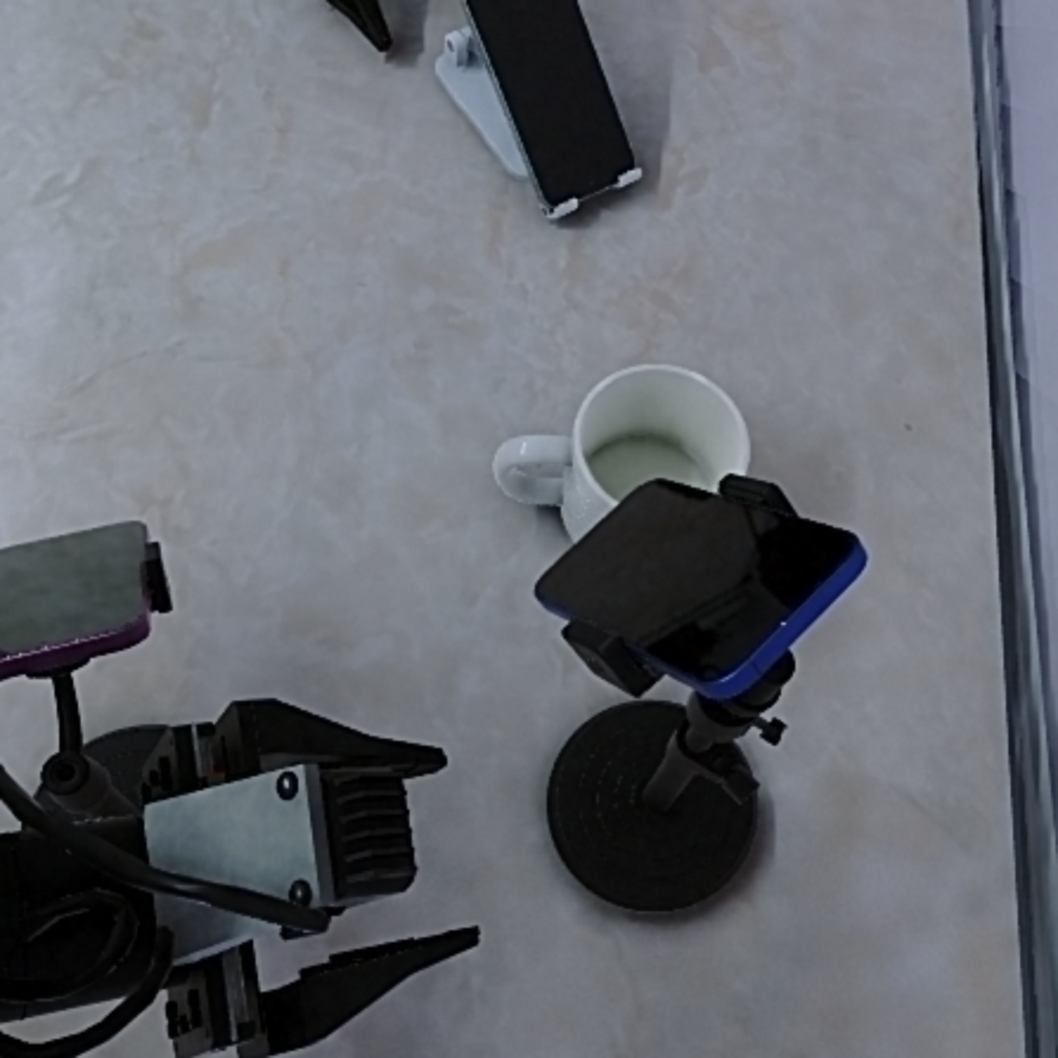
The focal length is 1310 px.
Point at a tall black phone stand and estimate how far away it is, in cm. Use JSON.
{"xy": [642, 775], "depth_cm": 69.6}
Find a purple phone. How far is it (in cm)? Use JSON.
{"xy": [60, 578], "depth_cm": 54.3}
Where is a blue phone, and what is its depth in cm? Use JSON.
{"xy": [732, 614], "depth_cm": 42.2}
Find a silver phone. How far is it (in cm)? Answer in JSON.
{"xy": [557, 157], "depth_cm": 81.7}
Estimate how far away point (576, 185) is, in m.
0.827
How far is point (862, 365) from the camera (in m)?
0.841
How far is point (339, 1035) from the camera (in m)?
0.643
